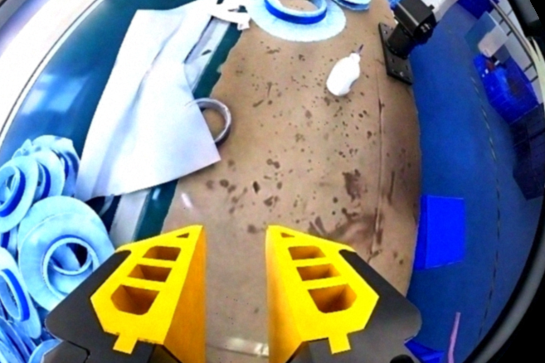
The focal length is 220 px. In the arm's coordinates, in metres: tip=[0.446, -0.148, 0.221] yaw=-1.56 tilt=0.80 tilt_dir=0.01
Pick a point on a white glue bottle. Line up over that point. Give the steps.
White glue bottle: pixel (344, 75)
Going straight down, the gripper lands at: (236, 232)
Error right in the picture ≈ 0.163 m
Error up in the picture ≈ 0.220 m
Picture right, in the arm's axes = (cos(yaw), sin(yaw)) = (cos(-1.56), sin(-1.56)) = (0.011, -1.000)
Picture up, in the arm's axes = (-sin(yaw), cos(yaw)) = (1.000, 0.011)
Move = error right · picture right + error up · picture up = 0.163 · (0.011, -1.000) + 0.220 · (1.000, 0.011) = (0.222, -0.161) m
New position = tip + move = (0.446, -0.148) + (0.222, -0.161) = (0.668, -0.309) m
Distance to move = √(0.222² + (-0.161)²) = 0.274 m
Lined up before moving (within 0.02 m)? 0.274 ≥ 0.02, so no
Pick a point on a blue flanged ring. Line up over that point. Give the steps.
Blue flanged ring: pixel (37, 249)
Going straight down, the gripper lands at: (236, 232)
Error right in the picture ≈ -0.228 m
Error up in the picture ≈ -0.045 m
Picture right, in the arm's axes = (cos(yaw), sin(yaw)) = (cos(-1.56), sin(-1.56)) = (0.011, -1.000)
Picture up, in the arm's axes = (-sin(yaw), cos(yaw)) = (1.000, 0.011)
Move = error right · picture right + error up · picture up = -0.228 · (0.011, -1.000) + (-0.045) · (1.000, 0.011) = (-0.048, 0.228) m
New position = tip + move = (0.446, -0.148) + (-0.048, 0.228) = (0.398, 0.080) m
Distance to move = √((-0.048)² + 0.228²) = 0.233 m
Lined up before moving (within 0.02 m)? 0.233 ≥ 0.02, so no
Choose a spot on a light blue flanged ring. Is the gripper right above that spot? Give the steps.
Light blue flanged ring: pixel (283, 28)
Going straight down, the gripper lands at: (236, 232)
Error right in the picture ≈ 0.051 m
Error up in the picture ≈ 0.215 m
Picture right, in the arm's axes = (cos(yaw), sin(yaw)) = (cos(-1.56), sin(-1.56)) = (0.011, -1.000)
Picture up, in the arm's axes = (-sin(yaw), cos(yaw)) = (1.000, 0.011)
Move = error right · picture right + error up · picture up = 0.051 · (0.011, -1.000) + 0.215 · (1.000, 0.011) = (0.216, -0.049) m
New position = tip + move = (0.446, -0.148) + (0.216, -0.049) = (0.662, -0.197) m
Distance to move = √(0.216² + (-0.049)²) = 0.221 m
Lined up (within 0.02 m)? 0.221 ≥ 0.02, so no
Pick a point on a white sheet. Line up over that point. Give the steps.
White sheet: pixel (138, 149)
Going straight down, the gripper lands at: (236, 232)
Error right in the picture ≈ -0.143 m
Error up in the picture ≈ 0.110 m
Picture right, in the arm's axes = (cos(yaw), sin(yaw)) = (cos(-1.56), sin(-1.56)) = (0.011, -1.000)
Picture up, in the arm's axes = (-sin(yaw), cos(yaw)) = (1.000, 0.011)
Move = error right · picture right + error up · picture up = -0.143 · (0.011, -1.000) + 0.110 · (1.000, 0.011) = (0.108, 0.144) m
New position = tip + move = (0.446, -0.148) + (0.108, 0.144) = (0.554, -0.004) m
Distance to move = √(0.108² + 0.144²) = 0.180 m
Lined up before moving (within 0.02 m)? 0.180 ≥ 0.02, so no
